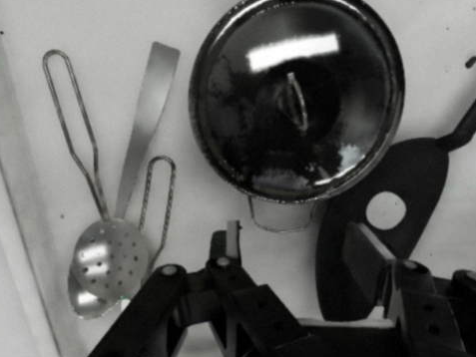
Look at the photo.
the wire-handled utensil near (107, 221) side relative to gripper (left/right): left
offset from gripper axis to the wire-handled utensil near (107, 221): left: 0.11m, down: 0.01m
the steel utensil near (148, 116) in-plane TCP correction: left: 0.08m, up: 0.06m
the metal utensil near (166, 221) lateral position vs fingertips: left: 0.07m
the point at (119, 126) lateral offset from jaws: left: 0.10m
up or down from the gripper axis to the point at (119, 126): up
